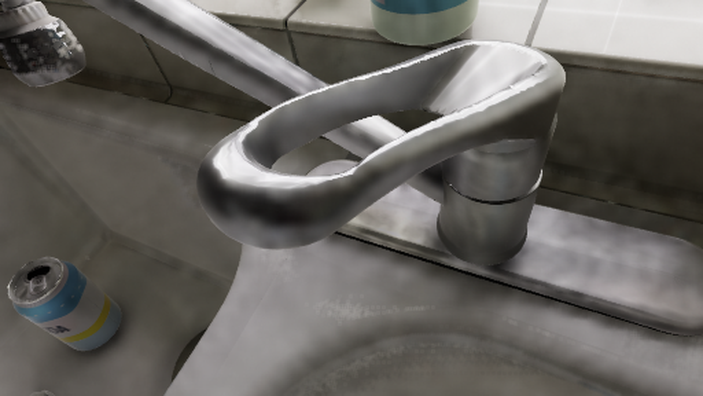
Which one is less deep in the scene, pixel (451, 125) or pixel (580, 50)? Reply in plain English.
Answer:
In this photo, of pixel (451, 125) and pixel (580, 50), the one closer to the camera is pixel (451, 125).
closest to cam between pixel (657, 215) and pixel (334, 156)? Reply in plain English.
Answer:
Depth-wise, of pixel (657, 215) and pixel (334, 156), the nearer is pixel (657, 215).
Taking depth into account, what's the distance between pixel (580, 50) and pixel (548, 69)? Reply in plain English.
Answer:
Measured point to point, pixel (580, 50) and pixel (548, 69) are 9 centimetres apart.
quick q: pixel (548, 69) farther from cam than pixel (702, 151)? Return a boolean.
Answer:
false
What's the distance to pixel (21, 21) from the camera position? Reply in plain English.
Answer:
From the viewpoint of this photo, pixel (21, 21) is 21 centimetres away.
What's the distance between pixel (451, 125) and pixel (702, 151)? Reply in plain English.
Answer:
The actual distance between pixel (451, 125) and pixel (702, 151) is close to 21 centimetres.
